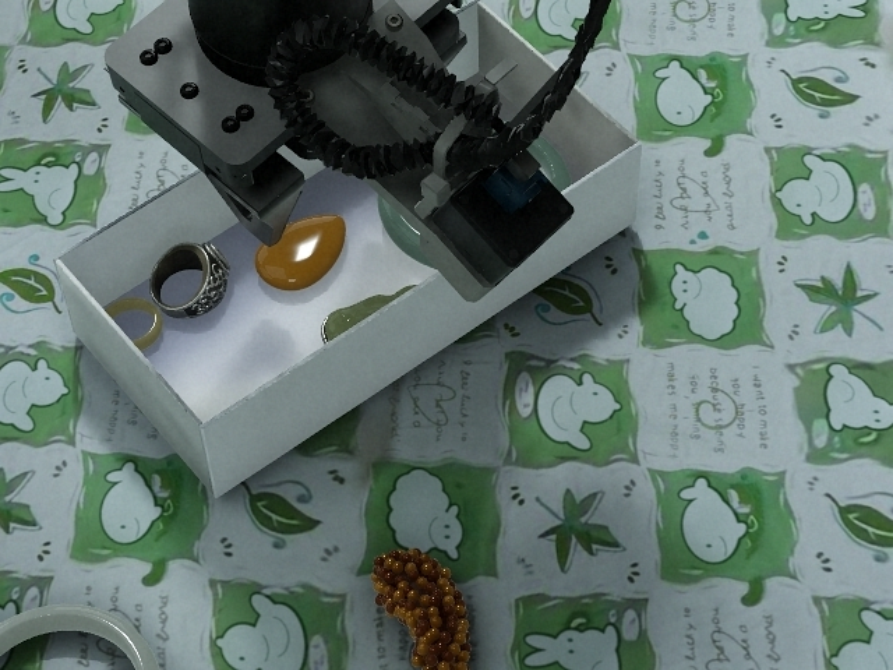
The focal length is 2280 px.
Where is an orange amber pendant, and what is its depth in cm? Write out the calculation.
Location: (318, 249)
Edges: (265, 281), (344, 221)
Apparent span = sqrt((344 - 265)^2 + (281 - 221)^2) = 99 px
True span: about 3.8 cm
Depth = focal length * true span / apparent span = 2280 * 3.8 / 99 = 87.5 cm
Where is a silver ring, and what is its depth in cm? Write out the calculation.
Location: (209, 258)
Edges: (149, 279), (227, 279)
Apparent span = 227 - 149 = 78 px
True span: about 2.8 cm
Depth = focal length * true span / apparent span = 2280 * 2.8 / 78 = 81.8 cm
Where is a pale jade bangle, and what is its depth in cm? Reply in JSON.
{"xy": [136, 649], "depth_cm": 73.4}
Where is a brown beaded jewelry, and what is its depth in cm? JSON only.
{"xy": [436, 606], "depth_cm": 73.6}
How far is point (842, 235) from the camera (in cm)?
83.4
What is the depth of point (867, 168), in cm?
85.1
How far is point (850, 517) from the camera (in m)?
0.76
